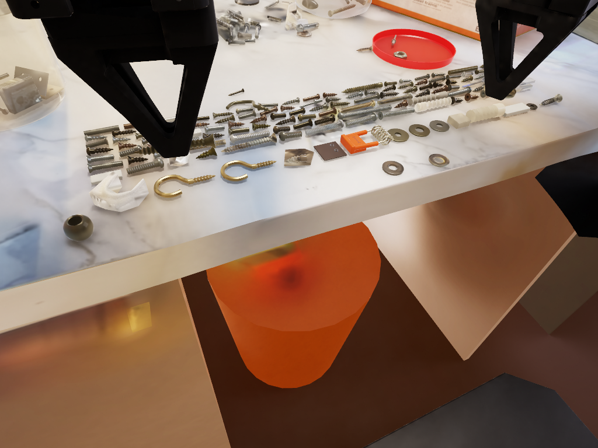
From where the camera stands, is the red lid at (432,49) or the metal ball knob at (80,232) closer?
metal ball knob

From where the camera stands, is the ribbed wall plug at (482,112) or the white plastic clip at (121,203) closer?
white plastic clip

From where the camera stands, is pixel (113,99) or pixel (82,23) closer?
pixel (82,23)

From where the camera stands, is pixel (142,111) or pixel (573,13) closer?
pixel (142,111)

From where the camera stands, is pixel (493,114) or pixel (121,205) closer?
pixel (121,205)

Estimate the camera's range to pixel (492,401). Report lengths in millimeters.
674

